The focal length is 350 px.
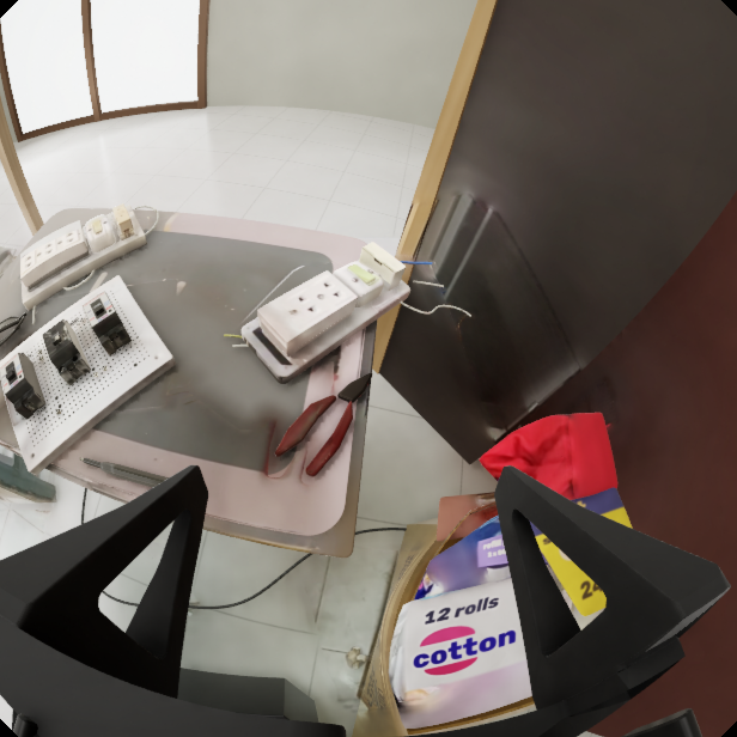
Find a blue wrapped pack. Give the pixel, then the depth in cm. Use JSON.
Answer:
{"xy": [463, 572], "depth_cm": 37.4}

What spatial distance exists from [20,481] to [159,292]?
26.83 inches

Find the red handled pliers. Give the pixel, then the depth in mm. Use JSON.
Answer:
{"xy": [334, 443], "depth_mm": 312}

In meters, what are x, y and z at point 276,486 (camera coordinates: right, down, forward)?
(-0.081, 0.104, 0.290)

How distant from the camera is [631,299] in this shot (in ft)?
1.300

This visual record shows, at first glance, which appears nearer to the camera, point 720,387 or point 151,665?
point 151,665

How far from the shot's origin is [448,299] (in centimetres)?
67.2

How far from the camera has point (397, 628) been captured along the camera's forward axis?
0.329 metres

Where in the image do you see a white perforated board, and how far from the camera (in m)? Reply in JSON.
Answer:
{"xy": [84, 354], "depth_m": 0.288}

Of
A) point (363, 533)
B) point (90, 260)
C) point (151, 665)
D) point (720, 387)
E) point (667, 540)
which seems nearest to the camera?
point (151, 665)

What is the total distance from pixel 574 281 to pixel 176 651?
0.574m

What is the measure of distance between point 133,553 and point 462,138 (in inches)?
23.35

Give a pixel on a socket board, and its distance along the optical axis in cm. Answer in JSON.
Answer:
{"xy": [71, 250], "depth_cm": 32.1}

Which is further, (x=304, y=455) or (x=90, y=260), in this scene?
(x=90, y=260)

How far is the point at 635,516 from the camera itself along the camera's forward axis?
1.835ft

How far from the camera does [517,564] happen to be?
3.51 inches

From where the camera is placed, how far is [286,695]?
0.443 m

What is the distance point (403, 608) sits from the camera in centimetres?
34.5

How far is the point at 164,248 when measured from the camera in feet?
1.315

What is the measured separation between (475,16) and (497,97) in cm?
13.4

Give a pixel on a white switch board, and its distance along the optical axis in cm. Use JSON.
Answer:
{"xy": [312, 334], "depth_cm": 34.4}

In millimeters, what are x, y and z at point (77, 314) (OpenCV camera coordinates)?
(-343, -64, 310)
